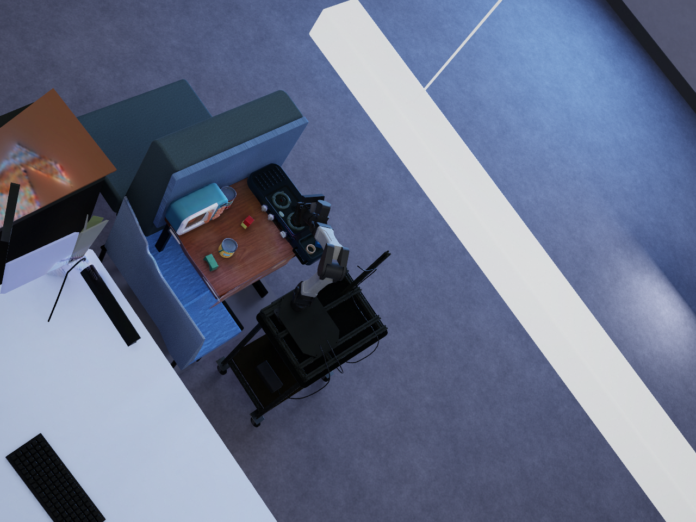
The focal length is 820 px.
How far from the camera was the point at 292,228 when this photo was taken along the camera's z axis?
11.378 feet

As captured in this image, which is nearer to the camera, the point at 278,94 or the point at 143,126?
the point at 278,94

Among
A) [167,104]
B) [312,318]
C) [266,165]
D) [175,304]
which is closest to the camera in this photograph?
[175,304]

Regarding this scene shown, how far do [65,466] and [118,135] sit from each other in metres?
1.575

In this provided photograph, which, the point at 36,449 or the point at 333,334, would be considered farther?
the point at 333,334

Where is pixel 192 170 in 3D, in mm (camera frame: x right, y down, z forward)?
(-584, -340, 3061)

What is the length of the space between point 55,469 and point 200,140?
4.275 ft

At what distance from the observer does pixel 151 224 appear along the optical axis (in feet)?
11.190

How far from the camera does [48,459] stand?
2.679 meters

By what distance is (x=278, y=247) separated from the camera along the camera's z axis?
3.452 m

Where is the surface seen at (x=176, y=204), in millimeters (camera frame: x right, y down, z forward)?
(-666, -221, 3168)

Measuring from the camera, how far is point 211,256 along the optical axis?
326.4cm

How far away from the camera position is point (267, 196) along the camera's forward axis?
348.6 centimetres

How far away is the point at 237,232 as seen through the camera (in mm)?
3398

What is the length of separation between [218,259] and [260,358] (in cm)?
66.5

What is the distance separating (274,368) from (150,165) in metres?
1.144

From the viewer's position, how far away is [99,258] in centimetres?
353.0
